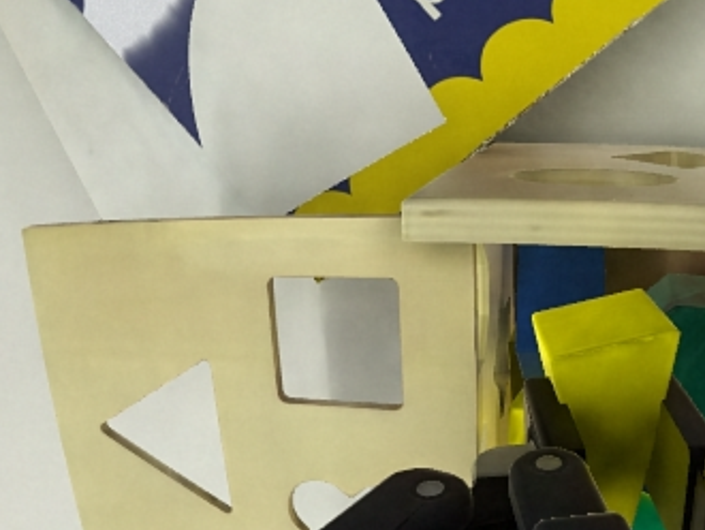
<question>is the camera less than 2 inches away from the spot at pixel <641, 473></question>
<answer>no</answer>
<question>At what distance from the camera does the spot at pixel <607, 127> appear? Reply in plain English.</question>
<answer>About 11.7 inches.</answer>
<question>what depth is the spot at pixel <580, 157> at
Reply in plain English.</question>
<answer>Looks like 10.0 inches.</answer>
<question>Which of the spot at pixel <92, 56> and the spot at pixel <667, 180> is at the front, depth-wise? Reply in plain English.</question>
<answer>The spot at pixel <667, 180>.</answer>
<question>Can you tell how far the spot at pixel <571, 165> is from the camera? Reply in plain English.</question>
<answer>It's 9.1 inches away.</answer>
